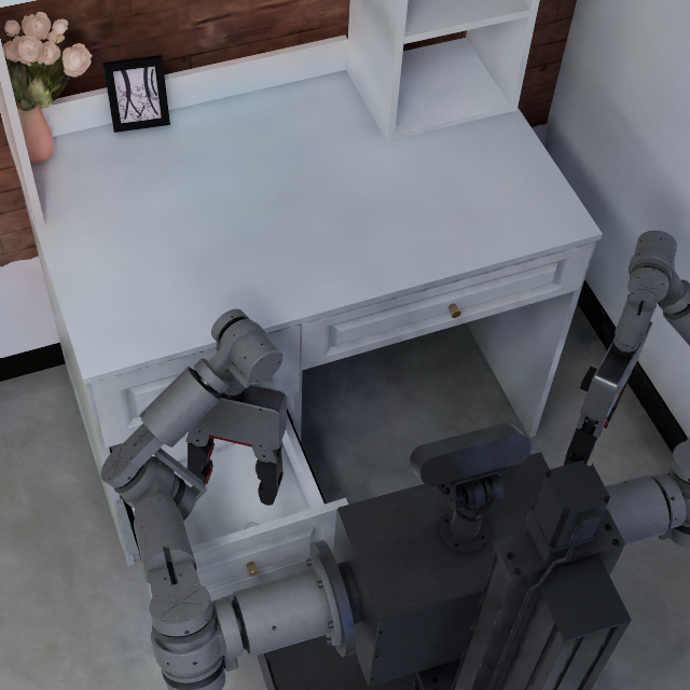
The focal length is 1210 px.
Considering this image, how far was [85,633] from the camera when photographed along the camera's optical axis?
2.575m

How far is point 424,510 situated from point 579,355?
1450mm

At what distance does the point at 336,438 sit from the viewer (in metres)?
2.894

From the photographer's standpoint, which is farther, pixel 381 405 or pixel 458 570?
pixel 381 405

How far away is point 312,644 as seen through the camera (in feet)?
7.012

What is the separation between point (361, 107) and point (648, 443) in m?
1.098

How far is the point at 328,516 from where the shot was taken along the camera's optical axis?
87.31 inches

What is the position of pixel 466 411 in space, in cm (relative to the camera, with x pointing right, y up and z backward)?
(29.6, -16.2, -295.7)

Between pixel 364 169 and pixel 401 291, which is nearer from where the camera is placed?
pixel 401 291

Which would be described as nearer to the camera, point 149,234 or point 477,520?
point 477,520

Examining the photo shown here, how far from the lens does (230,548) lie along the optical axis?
2.173 metres

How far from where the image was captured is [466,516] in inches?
64.82

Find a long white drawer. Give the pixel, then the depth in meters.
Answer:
(376, 320), 2.253 meters

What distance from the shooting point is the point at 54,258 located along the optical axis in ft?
7.268

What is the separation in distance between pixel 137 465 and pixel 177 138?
807mm

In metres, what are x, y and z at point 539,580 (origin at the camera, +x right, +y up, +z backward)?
(0.213, -0.258, -1.328)

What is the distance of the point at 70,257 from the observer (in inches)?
87.33

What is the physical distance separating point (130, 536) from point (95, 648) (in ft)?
0.825
